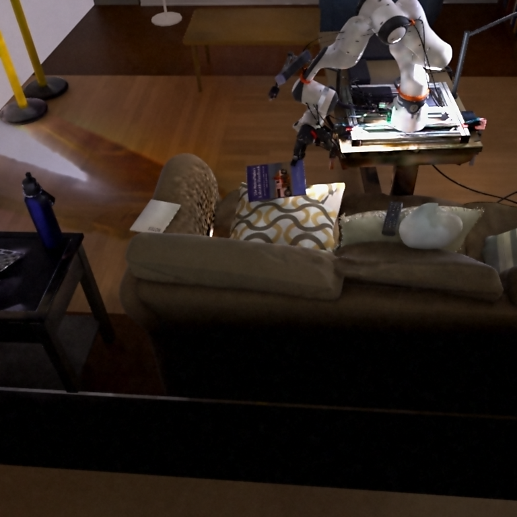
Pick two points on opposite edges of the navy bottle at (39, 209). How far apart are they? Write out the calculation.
Actual size ≈ 10.0 cm
Edge pixels: (29, 214), (53, 204)
Size in the image = sqrt((53 - 29)^2 + (214 - 204)^2) = 26 px
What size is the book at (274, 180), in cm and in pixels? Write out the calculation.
Actual size ≈ 23.2 cm
Edge pixels: (247, 184), (304, 177)
Size in the image = sqrt((304 - 247)^2 + (184 - 177)^2) = 57 px
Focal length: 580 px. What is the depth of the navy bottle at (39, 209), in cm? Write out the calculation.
Depth = focal length * actual size / size in the image = 580 * 10.0 / 26 = 223.1 cm
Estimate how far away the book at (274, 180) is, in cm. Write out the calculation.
Depth = focal length * actual size / size in the image = 580 * 23.2 / 57 = 236.1 cm
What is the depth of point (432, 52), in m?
2.218
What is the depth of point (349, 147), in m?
2.531
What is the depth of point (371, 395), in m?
2.218
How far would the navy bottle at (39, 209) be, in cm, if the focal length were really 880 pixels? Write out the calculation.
Depth = focal length * actual size / size in the image = 880 * 10.0 / 26 = 338.5 cm
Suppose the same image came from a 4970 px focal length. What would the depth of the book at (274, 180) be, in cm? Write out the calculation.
Depth = focal length * actual size / size in the image = 4970 * 23.2 / 57 = 2022.9 cm
